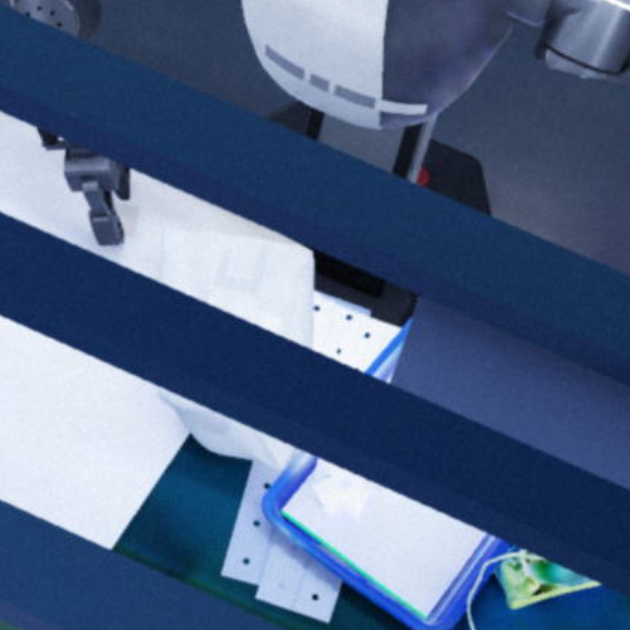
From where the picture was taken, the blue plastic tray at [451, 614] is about 2.68m away.
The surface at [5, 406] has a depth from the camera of 2.77m.
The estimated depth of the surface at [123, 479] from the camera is 2.74m.
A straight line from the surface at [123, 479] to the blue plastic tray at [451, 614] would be 0.40m long.
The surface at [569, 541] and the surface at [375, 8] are 0.81m apart.
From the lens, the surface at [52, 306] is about 1.77m away.
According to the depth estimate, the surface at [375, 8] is 2.39m from the camera.
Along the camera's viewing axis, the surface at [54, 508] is 2.71m out.
